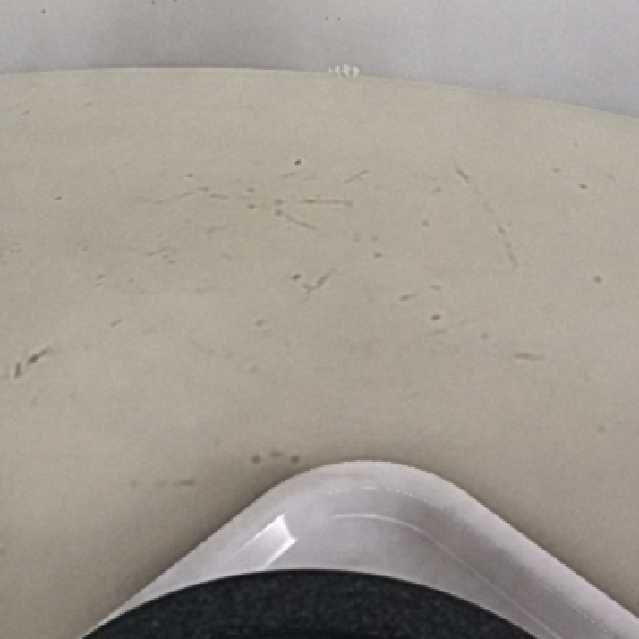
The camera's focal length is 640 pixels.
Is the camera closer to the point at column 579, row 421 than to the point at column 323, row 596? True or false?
False

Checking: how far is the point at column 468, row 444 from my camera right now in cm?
The depth of the point at column 468, row 444 is 16.5 centimetres.

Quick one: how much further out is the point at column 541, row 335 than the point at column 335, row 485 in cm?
From the camera, the point at column 541, row 335 is more distant than the point at column 335, row 485 by 5.2 centimetres.

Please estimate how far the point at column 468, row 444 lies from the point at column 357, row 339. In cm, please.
Going straight from the point at column 468, row 444 to the point at column 357, row 339 covers 5.0 centimetres.

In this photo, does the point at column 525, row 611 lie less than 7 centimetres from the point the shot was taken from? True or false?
False

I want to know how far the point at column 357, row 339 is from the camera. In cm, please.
Judging by eye, the point at column 357, row 339 is 19.7 centimetres from the camera.

